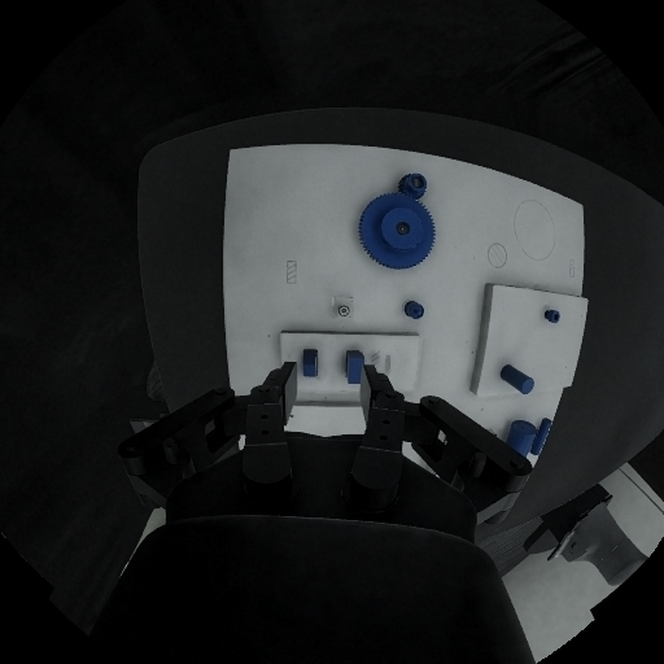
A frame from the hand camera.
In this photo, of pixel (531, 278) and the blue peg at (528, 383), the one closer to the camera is the blue peg at (528, 383).
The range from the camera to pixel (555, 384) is 22.5 cm.
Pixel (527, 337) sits 21.2 cm from the camera.
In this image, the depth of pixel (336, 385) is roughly 22.4 cm.
